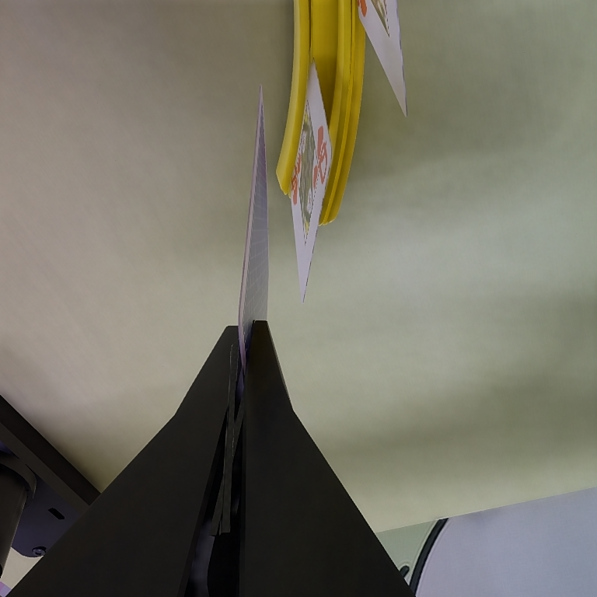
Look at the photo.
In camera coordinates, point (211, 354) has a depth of 12.2 cm.
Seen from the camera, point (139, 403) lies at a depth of 43.7 cm.
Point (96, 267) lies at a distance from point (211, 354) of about 25.9 cm.
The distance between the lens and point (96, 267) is 36.3 cm.
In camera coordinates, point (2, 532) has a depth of 39.8 cm.
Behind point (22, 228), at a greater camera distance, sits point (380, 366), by 7.2 cm.
